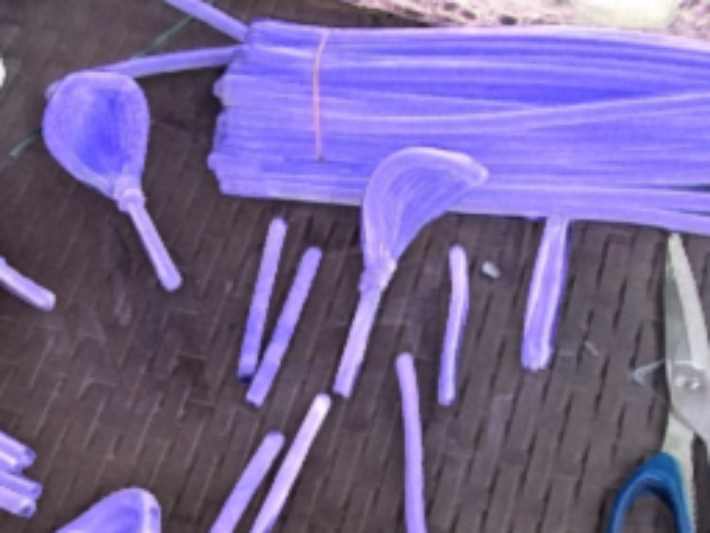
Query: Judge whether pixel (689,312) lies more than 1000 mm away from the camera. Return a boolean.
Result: false
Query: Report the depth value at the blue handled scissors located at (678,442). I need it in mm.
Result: 631 mm
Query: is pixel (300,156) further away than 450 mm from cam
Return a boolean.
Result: true
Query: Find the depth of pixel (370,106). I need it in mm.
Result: 709 mm
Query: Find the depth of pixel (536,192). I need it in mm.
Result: 704 mm
